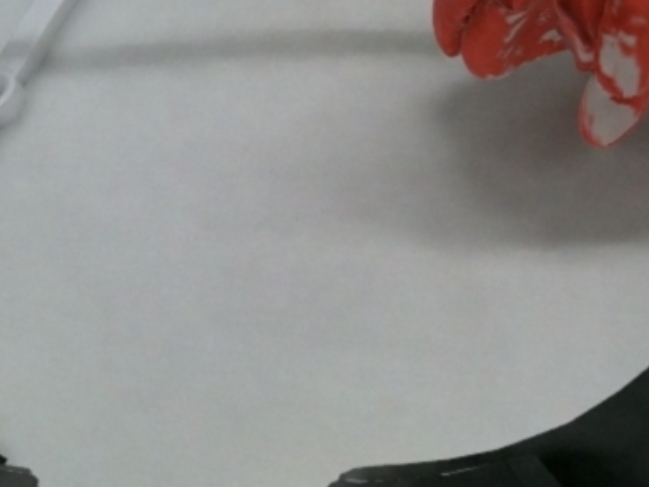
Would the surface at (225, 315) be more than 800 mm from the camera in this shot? Nope.
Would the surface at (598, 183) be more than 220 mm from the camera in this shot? Yep.
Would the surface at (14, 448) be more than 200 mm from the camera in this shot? Yep.
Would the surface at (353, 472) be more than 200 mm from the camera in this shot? Nope.
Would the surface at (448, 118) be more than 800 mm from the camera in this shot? Nope.
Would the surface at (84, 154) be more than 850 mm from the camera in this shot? Nope.
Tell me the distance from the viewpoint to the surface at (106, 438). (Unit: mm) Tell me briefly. Relative to the camera, the surface at (106, 438) sits at a depth of 301 mm.
